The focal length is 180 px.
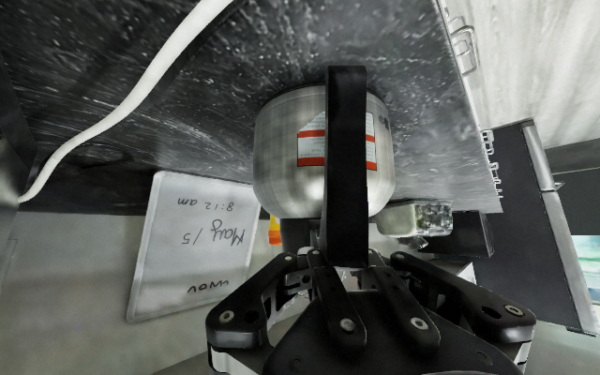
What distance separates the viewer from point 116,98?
0.20 m

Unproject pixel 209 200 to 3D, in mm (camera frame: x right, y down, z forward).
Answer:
(-241, 34, 489)

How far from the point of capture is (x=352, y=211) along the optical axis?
0.350 feet

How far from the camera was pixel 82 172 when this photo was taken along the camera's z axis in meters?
0.40

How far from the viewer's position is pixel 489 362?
59 millimetres

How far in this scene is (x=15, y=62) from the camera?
15.2 centimetres

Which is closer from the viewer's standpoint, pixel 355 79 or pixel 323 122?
pixel 355 79

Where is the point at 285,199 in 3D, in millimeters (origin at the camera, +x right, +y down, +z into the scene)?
(-13, 10, 163)

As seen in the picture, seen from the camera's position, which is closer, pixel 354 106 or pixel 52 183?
pixel 354 106

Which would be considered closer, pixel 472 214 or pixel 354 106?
pixel 354 106

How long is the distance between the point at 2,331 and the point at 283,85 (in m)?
0.62

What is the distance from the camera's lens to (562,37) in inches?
37.60

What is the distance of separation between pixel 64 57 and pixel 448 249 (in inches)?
81.84

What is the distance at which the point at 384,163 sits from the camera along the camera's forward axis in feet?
0.55

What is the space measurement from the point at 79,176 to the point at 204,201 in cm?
24.8

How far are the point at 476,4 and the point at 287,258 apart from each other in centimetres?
135.5

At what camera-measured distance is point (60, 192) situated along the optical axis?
37.5cm
